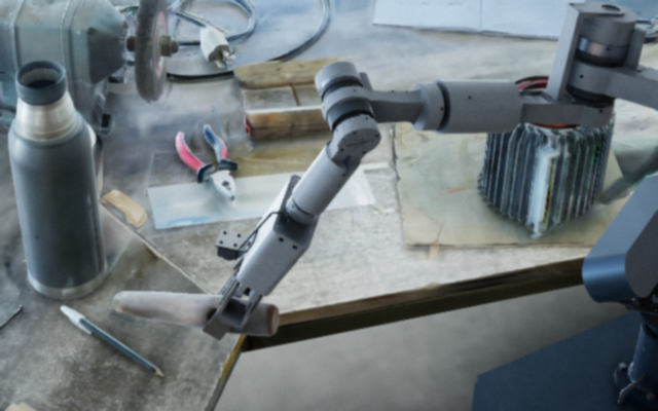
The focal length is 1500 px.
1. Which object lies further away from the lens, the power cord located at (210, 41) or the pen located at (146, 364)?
power cord
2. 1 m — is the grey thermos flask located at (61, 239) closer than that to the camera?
no
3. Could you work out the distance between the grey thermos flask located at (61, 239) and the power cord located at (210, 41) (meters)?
0.54
